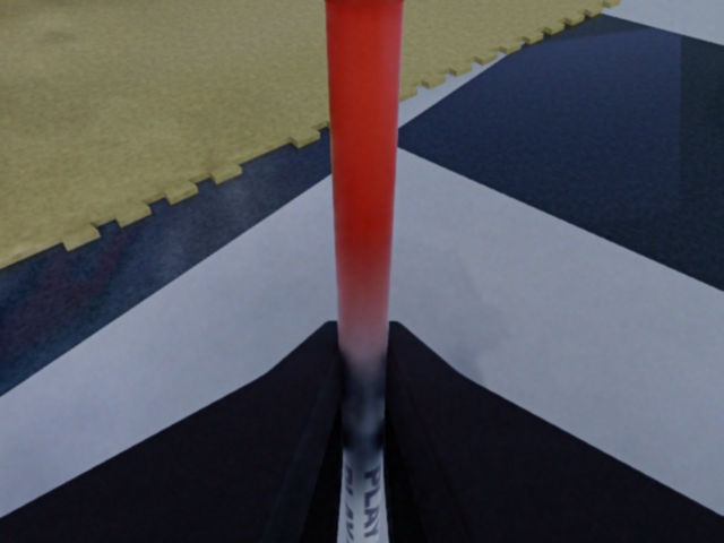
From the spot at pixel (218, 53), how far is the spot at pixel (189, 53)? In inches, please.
2.5 in

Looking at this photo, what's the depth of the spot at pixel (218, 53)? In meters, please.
1.242 m

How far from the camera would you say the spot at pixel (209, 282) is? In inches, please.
30.7 in

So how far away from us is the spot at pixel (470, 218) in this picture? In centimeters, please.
87.5 cm

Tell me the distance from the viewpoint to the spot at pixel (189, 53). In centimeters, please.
124.2 cm

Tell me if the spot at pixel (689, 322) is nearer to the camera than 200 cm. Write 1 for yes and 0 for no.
1

